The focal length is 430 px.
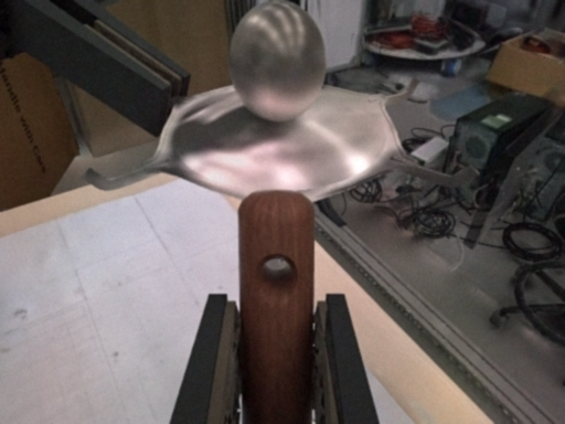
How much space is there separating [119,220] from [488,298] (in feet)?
3.923

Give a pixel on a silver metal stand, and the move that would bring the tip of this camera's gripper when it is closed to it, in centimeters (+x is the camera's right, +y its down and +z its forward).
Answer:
(284, 43), offset (0.2, -7.8, 2.4)

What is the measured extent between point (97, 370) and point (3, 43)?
0.427 metres

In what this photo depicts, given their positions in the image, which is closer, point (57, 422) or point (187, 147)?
point (187, 147)

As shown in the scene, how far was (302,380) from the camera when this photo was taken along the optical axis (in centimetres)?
9.4

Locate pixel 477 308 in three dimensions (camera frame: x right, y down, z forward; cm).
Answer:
(62.1, 30.8, 137.5)

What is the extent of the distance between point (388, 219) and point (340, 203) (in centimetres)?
20.6

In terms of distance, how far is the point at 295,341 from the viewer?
0.091m

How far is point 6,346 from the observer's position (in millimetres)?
536

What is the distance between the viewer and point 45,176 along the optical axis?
1.805 metres

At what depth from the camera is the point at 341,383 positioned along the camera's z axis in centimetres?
7.5

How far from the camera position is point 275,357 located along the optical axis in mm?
90

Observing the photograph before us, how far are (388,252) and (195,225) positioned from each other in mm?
1019

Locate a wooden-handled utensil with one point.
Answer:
(267, 342)

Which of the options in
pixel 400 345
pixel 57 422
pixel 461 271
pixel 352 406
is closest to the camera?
pixel 352 406

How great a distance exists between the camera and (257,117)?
0.492 ft

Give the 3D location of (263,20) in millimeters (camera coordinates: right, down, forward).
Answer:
(-6, -56, 126)

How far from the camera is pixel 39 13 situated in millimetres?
170

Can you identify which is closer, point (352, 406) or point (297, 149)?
point (352, 406)

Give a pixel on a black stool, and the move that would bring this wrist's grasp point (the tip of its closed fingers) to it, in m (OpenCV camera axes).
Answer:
[526,268], offset (0.760, 0.147, 1.238)
